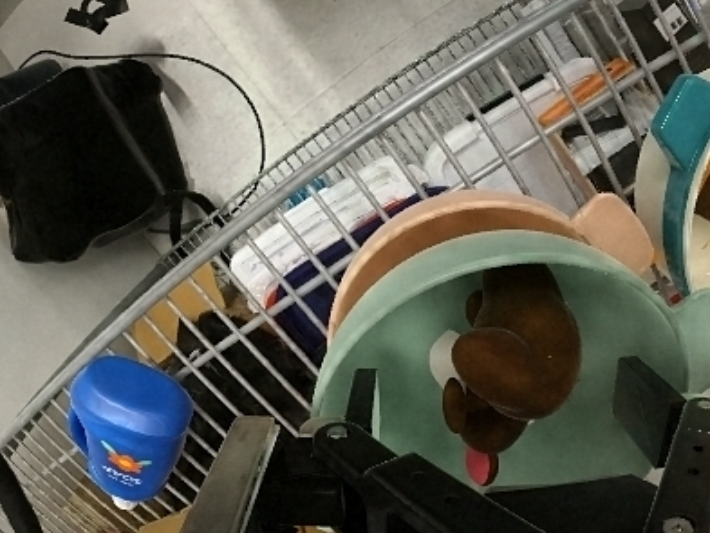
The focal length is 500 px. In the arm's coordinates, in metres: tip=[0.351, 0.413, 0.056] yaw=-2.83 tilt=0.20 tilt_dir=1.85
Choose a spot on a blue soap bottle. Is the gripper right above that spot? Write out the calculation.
Blue soap bottle: at (132, 434)
Where the gripper would land: (489, 355)
Error right in the picture ≈ -0.172 m
Error up in the picture ≈ -0.060 m
Picture right, in the arm's axes = (cos(yaw), sin(yaw)) = (cos(-2.83), sin(-2.83)) = (-0.952, -0.307)
Picture up, in the arm's axes = (-sin(yaw), cos(yaw)) = (0.307, -0.952)
Move = error right × picture right + error up × picture up = -0.172 × (-0.952, -0.307) + (-0.060) × (0.307, -0.952) = (0.145, 0.110) m
New position = tip + move = (0.351, 0.413) + (0.145, 0.110) = (0.496, 0.523) m
Distance to move = √(0.145² + 0.110²) = 0.182 m
Lined up (within 0.02 m)? 0.182 ≥ 0.02, so no
